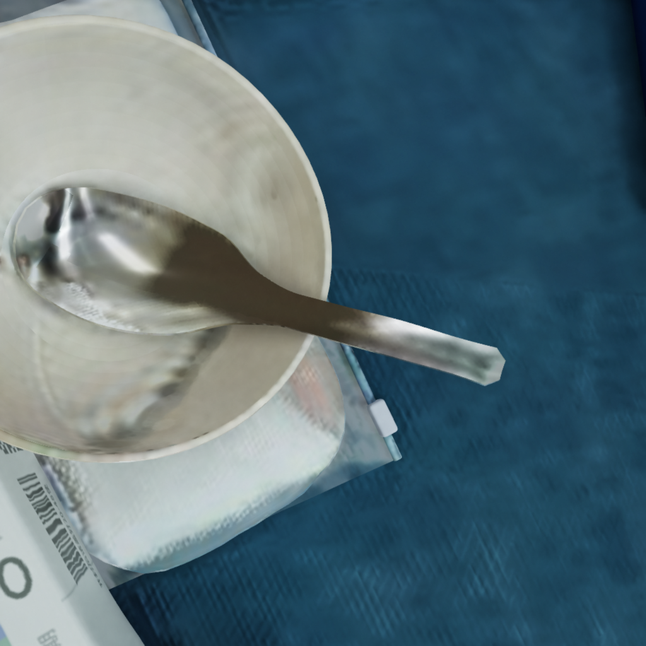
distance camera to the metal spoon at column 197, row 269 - 0.193 m
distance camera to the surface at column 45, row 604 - 0.159 m
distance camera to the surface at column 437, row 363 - 0.158 m
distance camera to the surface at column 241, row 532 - 0.212 m
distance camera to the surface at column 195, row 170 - 0.204 m
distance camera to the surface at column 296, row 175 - 0.183 m
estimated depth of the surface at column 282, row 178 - 0.188 m
